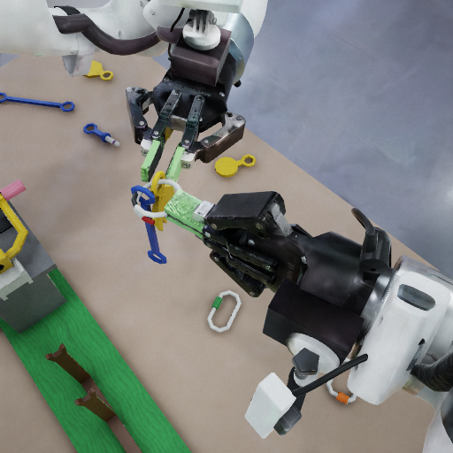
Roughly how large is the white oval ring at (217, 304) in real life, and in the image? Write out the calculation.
Actual span ≈ 5.8 cm
Opposite edges: (214, 329), (232, 292)
Span in the image = √((232 − 214)² + (329 − 292)²) = 41 px
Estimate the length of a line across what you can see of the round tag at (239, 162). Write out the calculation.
Actual span ≈ 6.8 cm
Opposite edges: (215, 169), (255, 159)
Span in the image = √((255 − 215)² + (169 − 159)²) = 41 px
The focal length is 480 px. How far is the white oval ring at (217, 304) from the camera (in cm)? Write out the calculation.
Distance from the camera = focal length × actual span ÷ span in the image = 480 × 5.8 ÷ 41 = 67.9 cm
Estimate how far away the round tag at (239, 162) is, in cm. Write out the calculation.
Distance from the camera = focal length × actual span ÷ span in the image = 480 × 6.8 ÷ 41 = 79.6 cm
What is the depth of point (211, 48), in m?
0.499
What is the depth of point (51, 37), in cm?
52.7
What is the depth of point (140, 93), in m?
0.511
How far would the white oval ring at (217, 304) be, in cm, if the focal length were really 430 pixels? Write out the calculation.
Distance from the camera = focal length × actual span ÷ span in the image = 430 × 5.8 ÷ 41 = 60.8 cm
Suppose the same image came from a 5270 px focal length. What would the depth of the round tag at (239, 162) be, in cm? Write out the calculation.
Distance from the camera = focal length × actual span ÷ span in the image = 5270 × 6.8 ÷ 41 = 874.0 cm
